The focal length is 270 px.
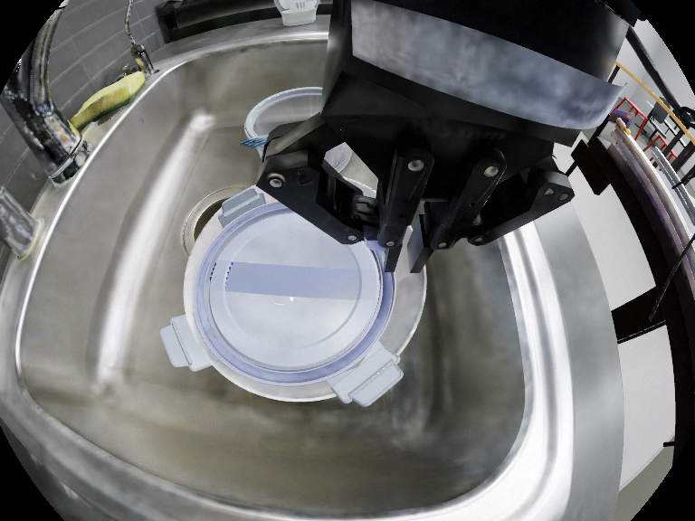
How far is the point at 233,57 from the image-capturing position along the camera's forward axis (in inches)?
11.54

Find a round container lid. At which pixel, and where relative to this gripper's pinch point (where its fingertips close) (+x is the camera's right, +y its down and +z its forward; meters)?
[338, 314], offset (-0.040, 0.036, 0.000)

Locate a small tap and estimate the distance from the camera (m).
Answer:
[138, 59], 0.226 m

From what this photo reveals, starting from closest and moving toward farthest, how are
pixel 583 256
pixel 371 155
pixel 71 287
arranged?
pixel 371 155
pixel 583 256
pixel 71 287

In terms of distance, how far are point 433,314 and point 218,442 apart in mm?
216

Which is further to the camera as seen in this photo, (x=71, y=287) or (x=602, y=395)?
(x=71, y=287)

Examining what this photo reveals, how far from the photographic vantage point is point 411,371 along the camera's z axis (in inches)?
8.57

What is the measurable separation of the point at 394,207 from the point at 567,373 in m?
0.123

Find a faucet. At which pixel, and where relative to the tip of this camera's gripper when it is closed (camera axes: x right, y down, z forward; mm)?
(75, 136), offset (-321, -130, -21)

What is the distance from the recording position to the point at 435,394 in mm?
195

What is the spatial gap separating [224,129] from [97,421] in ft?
1.426

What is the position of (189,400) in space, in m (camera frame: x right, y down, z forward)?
(-0.151, 0.134, 0.198)

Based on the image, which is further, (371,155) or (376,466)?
(376,466)

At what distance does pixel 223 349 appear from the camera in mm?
150

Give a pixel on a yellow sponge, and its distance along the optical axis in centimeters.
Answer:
(128, 91), 20.5 centimeters

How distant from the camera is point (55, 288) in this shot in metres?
0.138

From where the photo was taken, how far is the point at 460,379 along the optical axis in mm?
170

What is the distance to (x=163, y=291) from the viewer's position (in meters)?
0.251

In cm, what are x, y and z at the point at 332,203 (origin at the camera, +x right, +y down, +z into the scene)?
(-0.6, -2.3, 10.7)

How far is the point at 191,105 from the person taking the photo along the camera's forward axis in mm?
341
